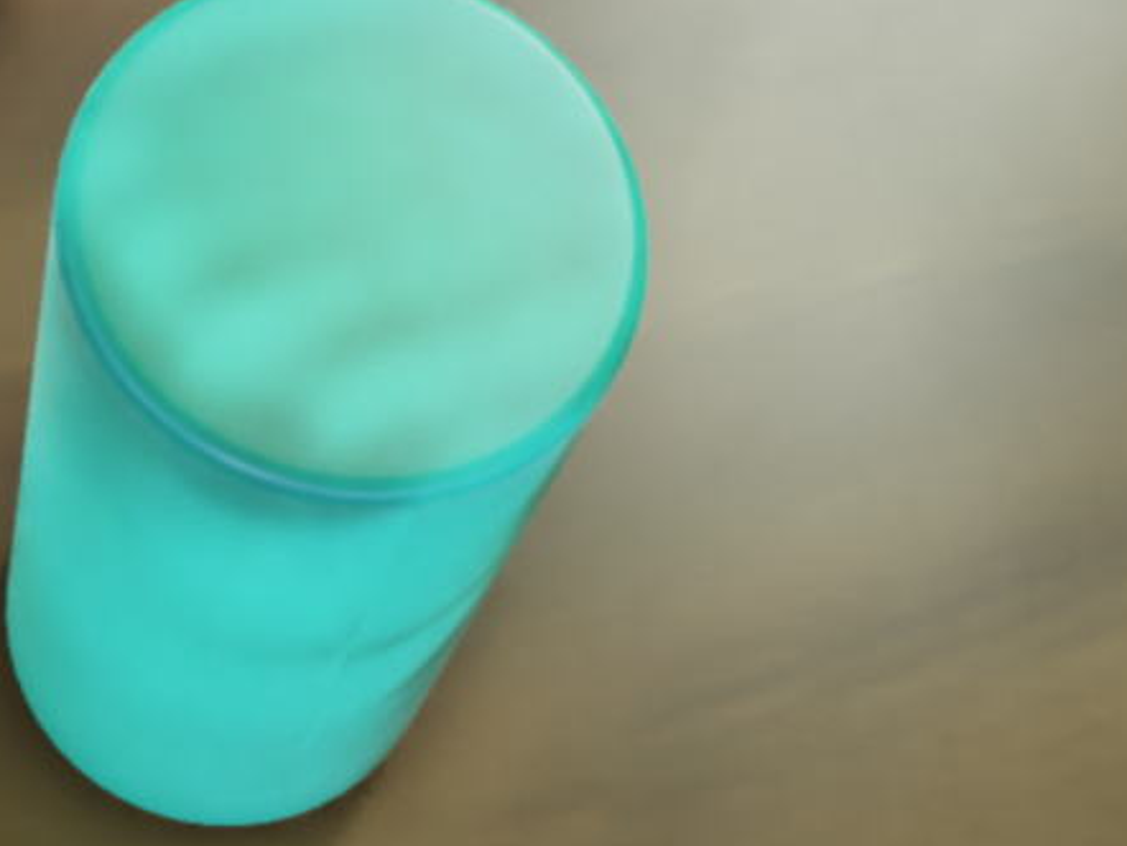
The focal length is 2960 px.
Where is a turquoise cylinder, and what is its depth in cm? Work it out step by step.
Location: (312, 261)
Endpoints: (48, 247), (524, 529)
Span in pixels = sqrt((524 - 48)**2 + (529 - 247)**2) = 553 px
Actual span ~ 2.8 cm
Depth = focal length * actual span / span in pixels = 2960 * 2.8 / 553 = 15.0 cm
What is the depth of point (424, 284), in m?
0.140
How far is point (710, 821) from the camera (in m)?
0.197
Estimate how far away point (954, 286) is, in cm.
21.5
